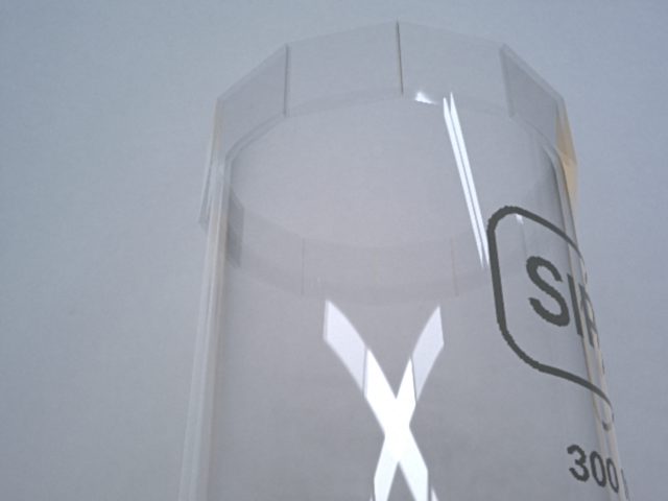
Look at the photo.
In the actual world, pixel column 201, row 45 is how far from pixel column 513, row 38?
Roughly 9.9 cm.
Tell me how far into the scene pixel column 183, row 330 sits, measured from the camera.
Around 18.1 cm.
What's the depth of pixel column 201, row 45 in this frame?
The camera is 23.5 cm from pixel column 201, row 45.
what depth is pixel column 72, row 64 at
I'd estimate 23.1 cm.
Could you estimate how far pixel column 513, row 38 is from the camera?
I'd say 23.7 cm.
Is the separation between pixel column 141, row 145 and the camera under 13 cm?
No
